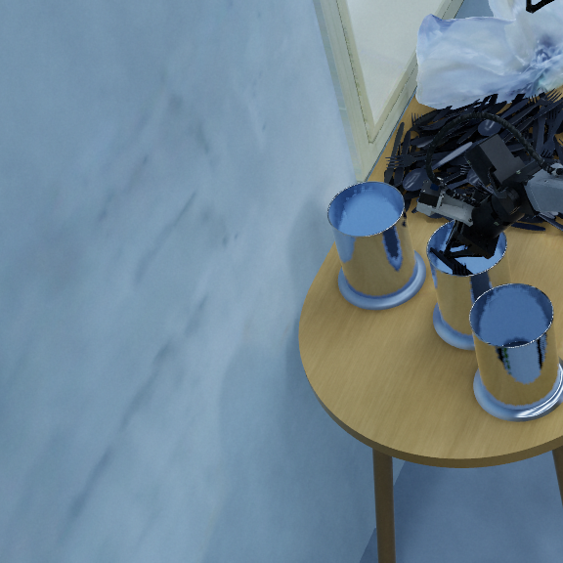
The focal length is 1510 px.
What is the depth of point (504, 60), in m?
2.742
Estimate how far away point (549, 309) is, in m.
2.305
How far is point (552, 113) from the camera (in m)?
2.789
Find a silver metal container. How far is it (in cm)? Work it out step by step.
Location: (369, 270)
Edge pixels: (352, 184), (392, 307)
Size in pixels = sqrt((392 - 352)**2 + (307 - 184)**2) = 129 px
Real size ~ 21.8 cm
Distance from the camera = focal length * real size / size in pixels = 1510 * 21.8 / 129 = 255.2 cm
